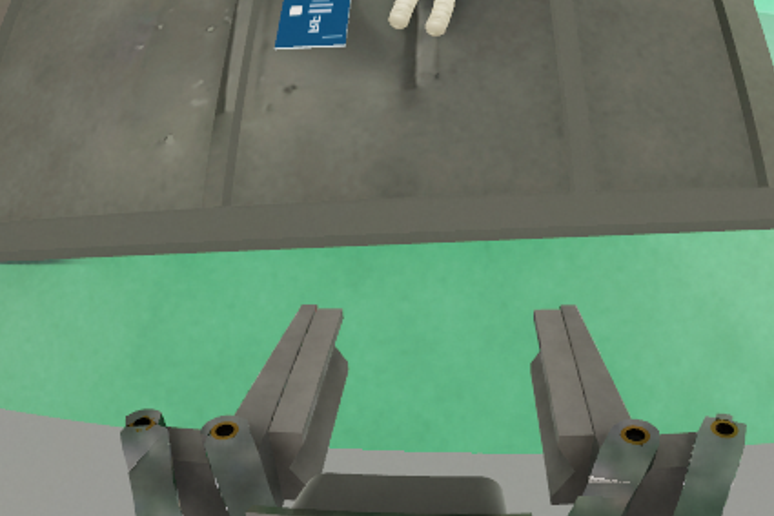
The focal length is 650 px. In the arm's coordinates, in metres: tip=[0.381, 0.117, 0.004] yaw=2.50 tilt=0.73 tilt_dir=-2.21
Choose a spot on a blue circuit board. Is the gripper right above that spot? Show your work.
Blue circuit board: at (303, 11)
Spot straight below the gripper: (445, 371)
Error right in the image: about -0.077 m
Error up in the image: about 0.182 m
Image right, in the arm's axes = (cos(yaw), sin(yaw)) = (cos(2.50), sin(2.50)) = (-0.801, 0.598)
Image up, in the arm's axes = (-sin(yaw), cos(yaw)) = (-0.598, -0.801)
Move = error right * image right + error up * image up = -0.077 * (-0.801, 0.598) + 0.182 * (-0.598, -0.801) = (-0.047, -0.192) m
Target = tip + move = (0.381, 0.117) + (-0.047, -0.192) = (0.334, -0.075) m
Distance to move = sqrt((-0.047)^2 + (-0.192)^2) = 0.198 m
Lined up (within 0.02 m)? 0.198 >= 0.02, so no
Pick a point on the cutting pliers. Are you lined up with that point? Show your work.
Cutting pliers: at (397, 17)
Spot straight below the gripper: (445, 371)
Error right in the image: about -0.025 m
Error up in the image: about 0.171 m
Image right, in the arm's axes = (cos(yaw), sin(yaw)) = (cos(2.50), sin(2.50)) = (-0.801, 0.598)
Image up, in the arm's axes = (-sin(yaw), cos(yaw)) = (-0.598, -0.801)
Move = error right * image right + error up * image up = -0.025 * (-0.801, 0.598) + 0.171 * (-0.598, -0.801) = (-0.082, -0.152) m
Target = tip + move = (0.381, 0.117) + (-0.082, -0.152) = (0.299, -0.035) m
Distance to move = sqrt((-0.082)^2 + (-0.152)^2) = 0.173 m
Lined up (within 0.02 m)? 0.173 >= 0.02, so no
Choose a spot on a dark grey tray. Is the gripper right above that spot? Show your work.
Dark grey tray: at (618, 22)
Spot straight below the gripper: (445, 371)
Error right in the image: about 0.089 m
Error up in the image: about 0.177 m
Image right, in the arm's axes = (cos(yaw), sin(yaw)) = (cos(2.50), sin(2.50)) = (-0.801, 0.598)
Image up, in the arm's axes = (-sin(yaw), cos(yaw)) = (-0.598, -0.801)
Move = error right * image right + error up * image up = 0.089 * (-0.801, 0.598) + 0.177 * (-0.598, -0.801) = (-0.177, -0.089) m
Target = tip + move = (0.381, 0.117) + (-0.177, -0.089) = (0.204, 0.028) m
Distance to move = sqrt((-0.177)^2 + (-0.089)^2) = 0.198 m
Lined up (within 0.02 m)? 0.198 >= 0.02, so no
